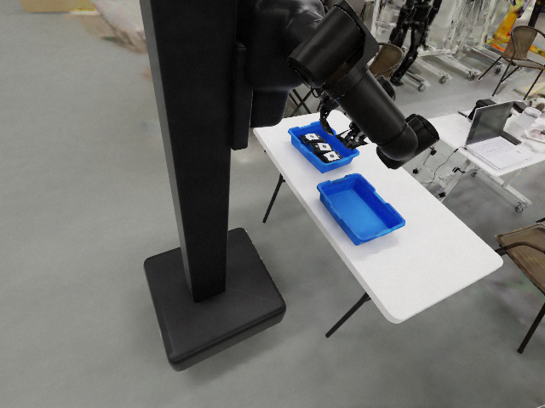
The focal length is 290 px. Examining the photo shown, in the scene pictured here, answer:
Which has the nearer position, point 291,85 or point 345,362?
point 291,85

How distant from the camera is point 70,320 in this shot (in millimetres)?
1541

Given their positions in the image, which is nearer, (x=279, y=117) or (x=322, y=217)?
(x=279, y=117)

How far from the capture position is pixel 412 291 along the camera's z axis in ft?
3.334

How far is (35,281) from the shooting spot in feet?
5.449

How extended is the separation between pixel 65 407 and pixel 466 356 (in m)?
2.044

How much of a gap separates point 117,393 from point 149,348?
0.708 feet

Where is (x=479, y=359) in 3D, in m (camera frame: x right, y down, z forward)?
(1.166, 0.874, 1.628)

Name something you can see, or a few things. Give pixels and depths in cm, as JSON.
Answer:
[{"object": "table", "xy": [452, 131], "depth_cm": 190.1}, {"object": "white tumbler", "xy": [524, 120], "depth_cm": 183.8}, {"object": "laptop", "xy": [493, 127], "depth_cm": 181.3}]

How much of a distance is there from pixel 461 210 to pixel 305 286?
1.580m

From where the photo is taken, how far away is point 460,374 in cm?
156.3

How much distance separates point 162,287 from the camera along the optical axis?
1.433m

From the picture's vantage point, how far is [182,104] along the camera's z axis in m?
0.658

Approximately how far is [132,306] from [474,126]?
2.247 m

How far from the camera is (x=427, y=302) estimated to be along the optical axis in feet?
3.268

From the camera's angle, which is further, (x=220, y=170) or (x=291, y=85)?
(x=220, y=170)

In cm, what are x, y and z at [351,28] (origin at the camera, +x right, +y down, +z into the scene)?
(13.9, -31.1, 51.2)

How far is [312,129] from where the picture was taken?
156.0cm
